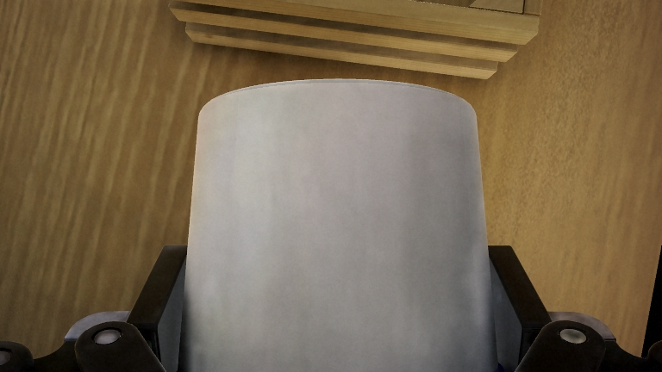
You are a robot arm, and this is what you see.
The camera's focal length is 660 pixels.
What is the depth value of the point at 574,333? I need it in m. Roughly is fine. ~0.13 meters.
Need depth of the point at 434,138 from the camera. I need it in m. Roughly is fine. ~0.14 meters.
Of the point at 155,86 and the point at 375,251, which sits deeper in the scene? The point at 155,86.
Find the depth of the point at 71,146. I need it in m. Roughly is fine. ~0.24 meters.
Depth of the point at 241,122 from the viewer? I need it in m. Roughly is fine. ~0.14 meters.
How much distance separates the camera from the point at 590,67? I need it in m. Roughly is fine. ~0.24 meters.
